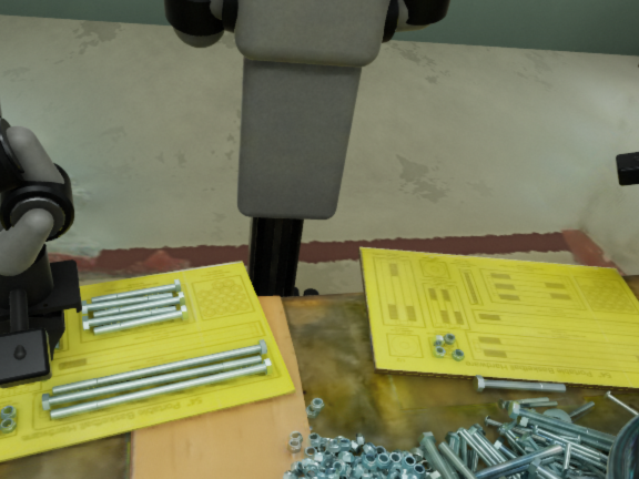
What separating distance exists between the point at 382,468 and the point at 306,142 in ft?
1.624

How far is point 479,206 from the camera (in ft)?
7.648

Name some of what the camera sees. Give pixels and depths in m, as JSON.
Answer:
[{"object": "silver bolt", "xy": [455, 461], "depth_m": 0.550}, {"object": "long bolt", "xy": [135, 385], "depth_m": 0.580}, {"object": "yellow template card", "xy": [554, 342], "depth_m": 0.724}]

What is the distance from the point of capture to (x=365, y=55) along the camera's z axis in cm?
76.4

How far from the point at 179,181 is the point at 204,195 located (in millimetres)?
140

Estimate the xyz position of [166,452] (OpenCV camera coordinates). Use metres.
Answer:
(-0.147, 0.206, 0.541)

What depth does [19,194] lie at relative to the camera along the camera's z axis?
1.450ft

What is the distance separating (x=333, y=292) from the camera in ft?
5.964

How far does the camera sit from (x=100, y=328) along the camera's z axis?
0.633m

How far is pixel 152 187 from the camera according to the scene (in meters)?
2.147

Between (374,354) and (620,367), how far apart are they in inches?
11.81

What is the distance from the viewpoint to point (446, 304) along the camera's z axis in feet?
2.468

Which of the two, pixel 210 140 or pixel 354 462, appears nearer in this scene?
pixel 354 462

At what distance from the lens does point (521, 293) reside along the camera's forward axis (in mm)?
790

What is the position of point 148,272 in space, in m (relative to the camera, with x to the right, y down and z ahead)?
(-0.544, 0.104, 1.777)

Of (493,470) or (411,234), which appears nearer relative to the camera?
(493,470)

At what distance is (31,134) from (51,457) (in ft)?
0.993

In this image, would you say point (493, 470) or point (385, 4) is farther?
point (385, 4)
